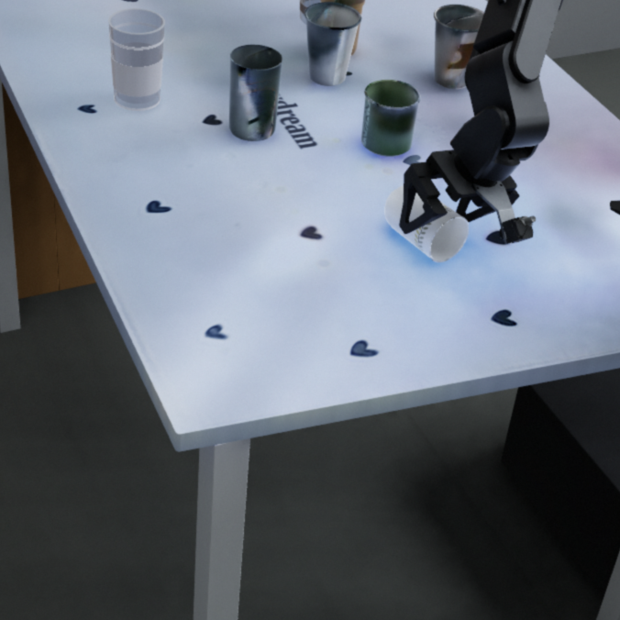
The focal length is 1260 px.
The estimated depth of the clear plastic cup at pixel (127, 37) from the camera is 1.66 m.
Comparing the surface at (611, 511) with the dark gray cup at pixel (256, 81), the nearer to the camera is the dark gray cup at pixel (256, 81).
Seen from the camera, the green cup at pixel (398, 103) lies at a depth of 1.71 m.
